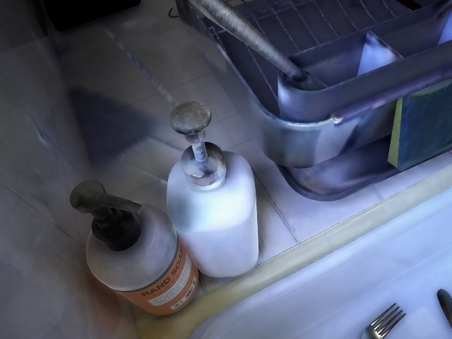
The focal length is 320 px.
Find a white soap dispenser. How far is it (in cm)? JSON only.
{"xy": [219, 237], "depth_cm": 23.9}
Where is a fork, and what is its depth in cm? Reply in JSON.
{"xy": [374, 334], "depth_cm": 43.0}
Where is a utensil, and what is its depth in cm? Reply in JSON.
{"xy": [228, 11], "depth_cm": 18.3}
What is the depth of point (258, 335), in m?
0.368
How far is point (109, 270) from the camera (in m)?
0.218
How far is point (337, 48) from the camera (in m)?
0.283
